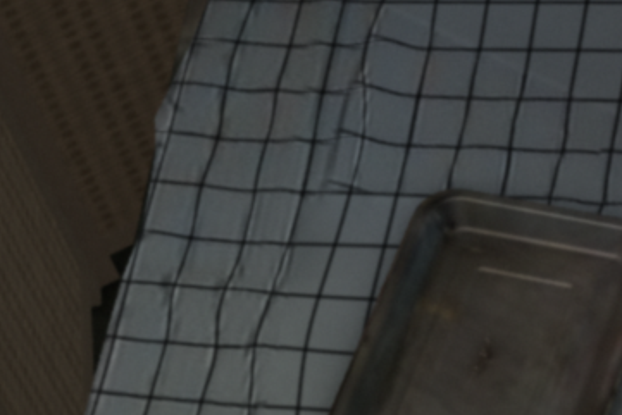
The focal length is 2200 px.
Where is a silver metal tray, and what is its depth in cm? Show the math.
Position in the image: (452, 319)
Endpoints: (372, 311), (615, 397)
Span in pixels = √((615 - 372)² + (397 - 311)²) = 258 px
Physical span ≈ 18.5 cm
Distance from the camera = focal length · physical span / span in pixels = 2200 · 18.5 / 258 = 157.8 cm
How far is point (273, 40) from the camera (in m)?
1.792
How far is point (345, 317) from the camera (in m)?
1.610
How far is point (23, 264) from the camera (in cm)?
227.9
